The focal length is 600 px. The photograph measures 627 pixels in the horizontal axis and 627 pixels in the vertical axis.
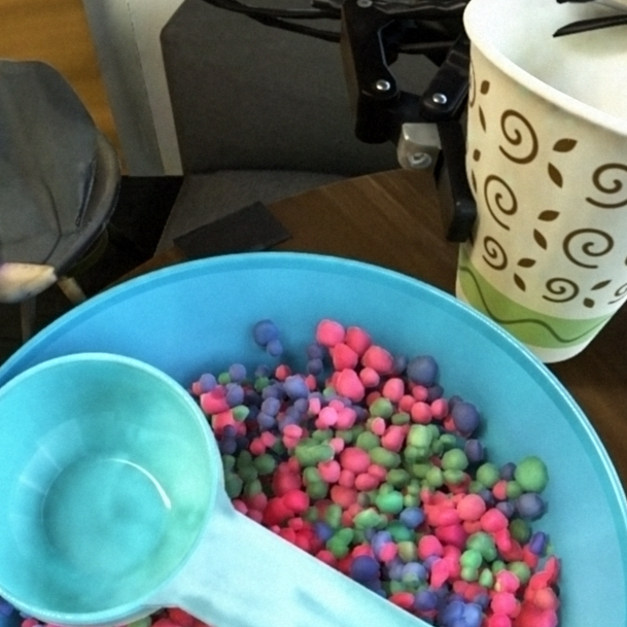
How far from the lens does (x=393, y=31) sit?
0.702 ft

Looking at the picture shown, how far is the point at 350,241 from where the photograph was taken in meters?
0.274

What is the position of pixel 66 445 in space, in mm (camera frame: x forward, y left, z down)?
(144, 64, 33)

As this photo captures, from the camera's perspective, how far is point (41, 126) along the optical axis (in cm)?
96.4

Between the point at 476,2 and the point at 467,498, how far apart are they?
135 millimetres

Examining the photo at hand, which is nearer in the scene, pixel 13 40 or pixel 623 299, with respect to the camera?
pixel 623 299

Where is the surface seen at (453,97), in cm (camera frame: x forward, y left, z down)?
(19.2, -4.7, -7.4)

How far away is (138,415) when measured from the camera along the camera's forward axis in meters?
0.145

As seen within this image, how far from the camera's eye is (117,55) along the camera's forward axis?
1.626 metres

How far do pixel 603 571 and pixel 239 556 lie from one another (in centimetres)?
8.5

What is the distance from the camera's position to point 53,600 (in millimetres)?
116

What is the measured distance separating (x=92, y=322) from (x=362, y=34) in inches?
5.48

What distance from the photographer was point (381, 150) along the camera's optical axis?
1244mm

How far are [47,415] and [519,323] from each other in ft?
0.490

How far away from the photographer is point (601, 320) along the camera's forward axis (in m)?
0.190

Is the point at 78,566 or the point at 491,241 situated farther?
the point at 491,241

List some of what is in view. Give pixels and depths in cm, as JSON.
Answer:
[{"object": "blue scoop", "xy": [57, 491], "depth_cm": 14.1}, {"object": "white paper cup", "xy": [614, 115], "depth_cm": 19.0}]

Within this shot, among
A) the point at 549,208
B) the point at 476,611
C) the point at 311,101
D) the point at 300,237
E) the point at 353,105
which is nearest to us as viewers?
the point at 476,611
